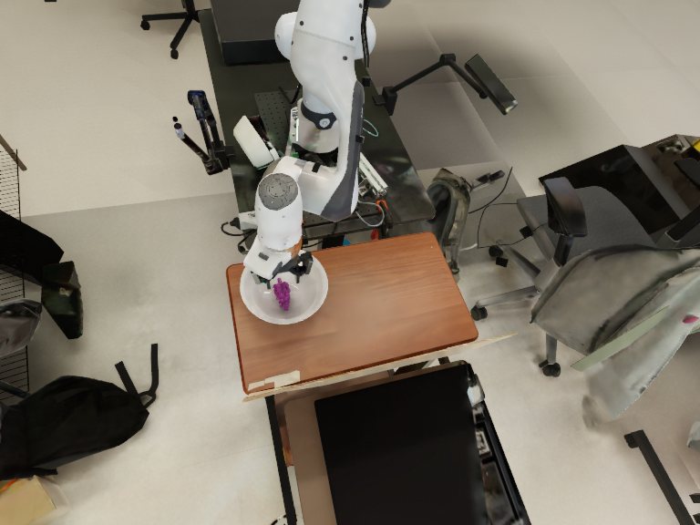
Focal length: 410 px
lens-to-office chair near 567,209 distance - 128.6 centimeters
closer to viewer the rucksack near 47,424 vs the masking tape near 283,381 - The masking tape
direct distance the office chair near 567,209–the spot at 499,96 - 44.4 centimeters
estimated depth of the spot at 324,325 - 101.7 centimeters
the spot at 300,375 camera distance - 94.6 centimeters
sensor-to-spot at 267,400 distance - 105.1 centimeters
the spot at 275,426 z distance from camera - 102.2 centimeters
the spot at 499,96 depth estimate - 108.6 centimeters
